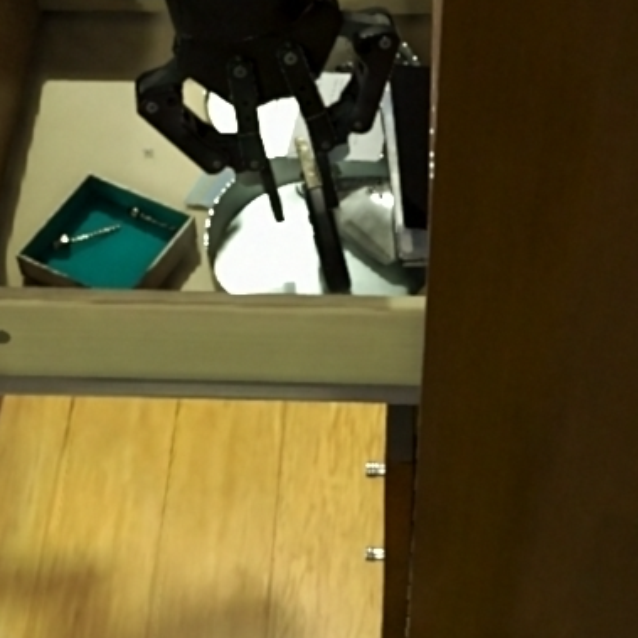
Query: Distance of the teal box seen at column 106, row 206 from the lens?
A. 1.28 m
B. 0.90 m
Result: B
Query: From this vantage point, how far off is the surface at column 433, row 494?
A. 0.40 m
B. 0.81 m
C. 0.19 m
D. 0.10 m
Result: B
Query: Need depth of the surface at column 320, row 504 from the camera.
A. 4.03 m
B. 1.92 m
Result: B
